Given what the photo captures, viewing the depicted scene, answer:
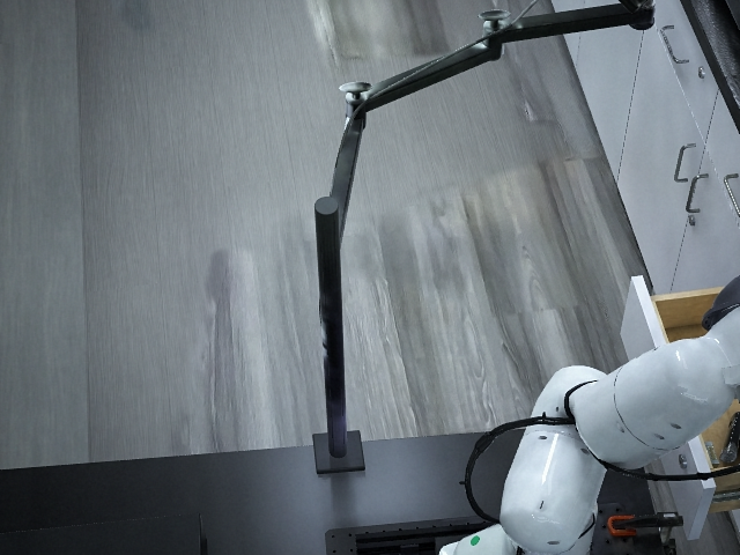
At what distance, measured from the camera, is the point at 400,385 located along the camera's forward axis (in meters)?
3.197

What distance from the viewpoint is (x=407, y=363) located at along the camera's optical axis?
10.612 ft

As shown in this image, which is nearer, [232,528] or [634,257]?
[232,528]

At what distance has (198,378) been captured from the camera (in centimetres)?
321.8

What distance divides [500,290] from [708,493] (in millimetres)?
1314

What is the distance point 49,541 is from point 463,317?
1482 mm

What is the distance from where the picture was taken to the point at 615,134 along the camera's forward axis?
3382mm

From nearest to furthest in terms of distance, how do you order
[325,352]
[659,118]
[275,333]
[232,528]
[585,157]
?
[325,352]
[232,528]
[659,118]
[275,333]
[585,157]

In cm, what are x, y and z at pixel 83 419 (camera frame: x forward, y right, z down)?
(315.4, -63.8, 31.6)

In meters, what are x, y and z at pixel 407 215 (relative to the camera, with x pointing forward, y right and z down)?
(3.519, 0.094, -0.154)

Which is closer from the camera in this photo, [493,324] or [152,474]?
[152,474]

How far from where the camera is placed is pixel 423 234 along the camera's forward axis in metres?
3.480

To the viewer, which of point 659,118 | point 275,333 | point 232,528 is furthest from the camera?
point 275,333

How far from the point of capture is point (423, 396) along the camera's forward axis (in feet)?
10.425

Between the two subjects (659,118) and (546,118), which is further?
(546,118)

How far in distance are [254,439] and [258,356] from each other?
0.226 metres

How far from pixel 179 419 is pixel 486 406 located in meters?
0.683

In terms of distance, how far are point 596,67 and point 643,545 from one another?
65.58 inches

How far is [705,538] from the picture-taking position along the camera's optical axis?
9.649 feet

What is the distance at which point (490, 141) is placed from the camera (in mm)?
3676

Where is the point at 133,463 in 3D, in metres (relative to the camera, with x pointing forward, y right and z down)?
(2.212, -0.370, 0.290)

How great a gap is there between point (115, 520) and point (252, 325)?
119.6 cm

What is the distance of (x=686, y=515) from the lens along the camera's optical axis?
86.37 inches
